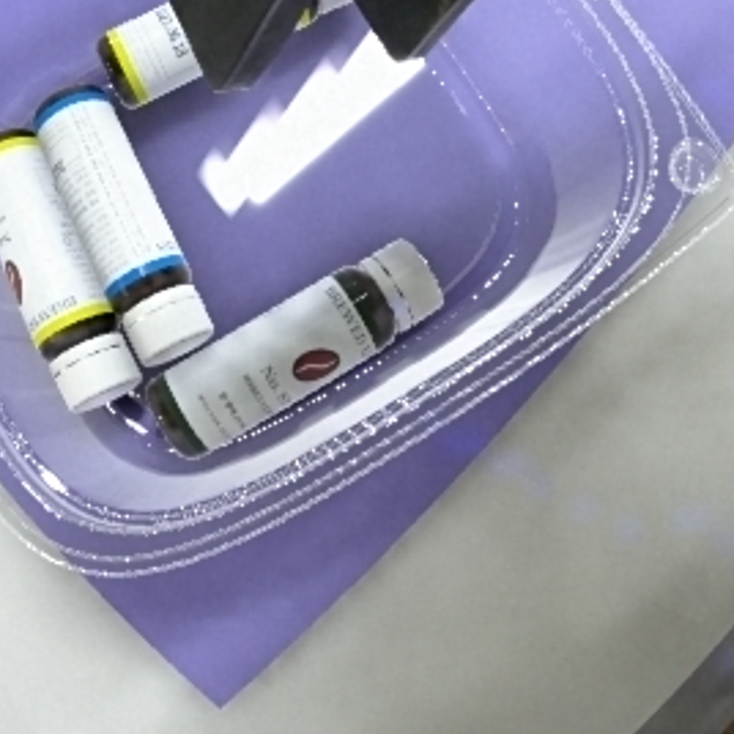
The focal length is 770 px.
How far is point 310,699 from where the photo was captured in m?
0.208

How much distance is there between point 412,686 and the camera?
21.1cm

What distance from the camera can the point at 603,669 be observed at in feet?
0.704

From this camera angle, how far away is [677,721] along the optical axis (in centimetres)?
21.6

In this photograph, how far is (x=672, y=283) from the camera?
22.4cm

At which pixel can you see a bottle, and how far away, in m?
(113, 209), 0.186 m

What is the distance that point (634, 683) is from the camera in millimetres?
215

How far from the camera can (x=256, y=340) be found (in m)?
0.187

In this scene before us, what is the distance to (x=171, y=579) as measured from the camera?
0.205 m
